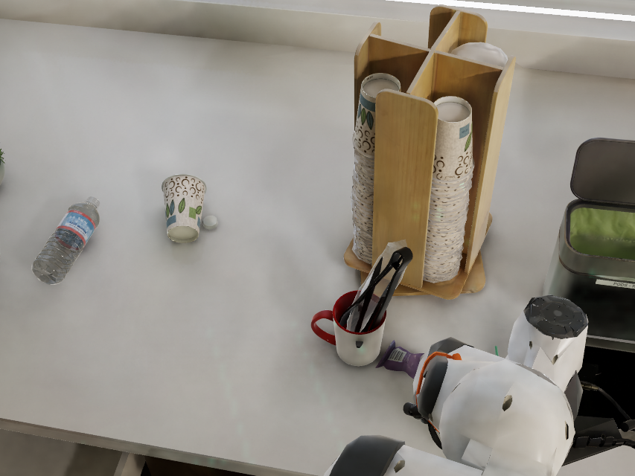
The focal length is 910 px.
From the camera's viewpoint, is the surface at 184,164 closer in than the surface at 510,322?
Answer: Nope.
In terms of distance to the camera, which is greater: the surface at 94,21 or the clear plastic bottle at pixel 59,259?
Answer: The surface at 94,21 is more distant.
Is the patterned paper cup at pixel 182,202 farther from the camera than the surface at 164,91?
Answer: Nope.
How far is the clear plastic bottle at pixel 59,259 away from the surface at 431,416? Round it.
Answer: Just about 1.0 m.
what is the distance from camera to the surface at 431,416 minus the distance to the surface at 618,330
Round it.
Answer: Depth difference is -0.7 m.
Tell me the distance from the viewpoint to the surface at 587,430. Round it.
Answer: The surface at 587,430 sits about 1.1 m away.
